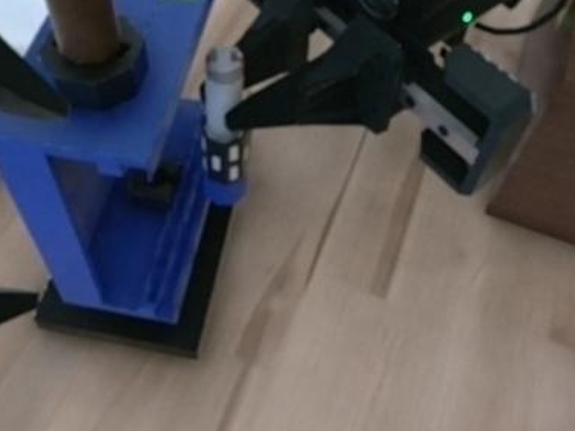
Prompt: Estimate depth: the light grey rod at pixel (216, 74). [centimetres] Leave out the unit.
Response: 26

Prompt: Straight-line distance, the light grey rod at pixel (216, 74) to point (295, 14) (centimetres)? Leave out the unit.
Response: 6

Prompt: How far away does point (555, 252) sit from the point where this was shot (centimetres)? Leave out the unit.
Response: 41

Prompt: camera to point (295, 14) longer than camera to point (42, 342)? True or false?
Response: False.

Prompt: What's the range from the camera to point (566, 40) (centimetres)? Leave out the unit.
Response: 33

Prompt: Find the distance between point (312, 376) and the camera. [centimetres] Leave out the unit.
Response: 36

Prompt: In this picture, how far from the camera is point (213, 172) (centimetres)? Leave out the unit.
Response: 31

